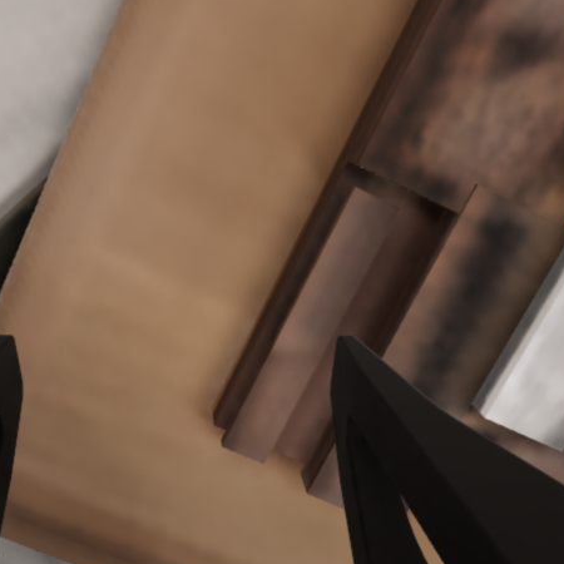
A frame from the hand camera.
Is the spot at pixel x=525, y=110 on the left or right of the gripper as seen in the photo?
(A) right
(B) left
A
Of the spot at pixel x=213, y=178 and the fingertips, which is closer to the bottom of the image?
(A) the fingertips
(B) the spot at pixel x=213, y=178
A
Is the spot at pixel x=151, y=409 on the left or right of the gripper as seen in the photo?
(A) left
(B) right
A
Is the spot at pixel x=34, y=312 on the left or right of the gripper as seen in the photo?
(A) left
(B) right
A
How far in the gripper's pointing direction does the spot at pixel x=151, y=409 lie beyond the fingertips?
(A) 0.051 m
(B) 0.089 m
B
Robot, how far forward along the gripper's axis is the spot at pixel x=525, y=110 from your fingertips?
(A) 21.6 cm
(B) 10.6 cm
B
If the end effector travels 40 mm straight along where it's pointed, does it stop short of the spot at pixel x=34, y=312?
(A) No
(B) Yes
B
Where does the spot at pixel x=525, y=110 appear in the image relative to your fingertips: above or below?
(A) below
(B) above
B
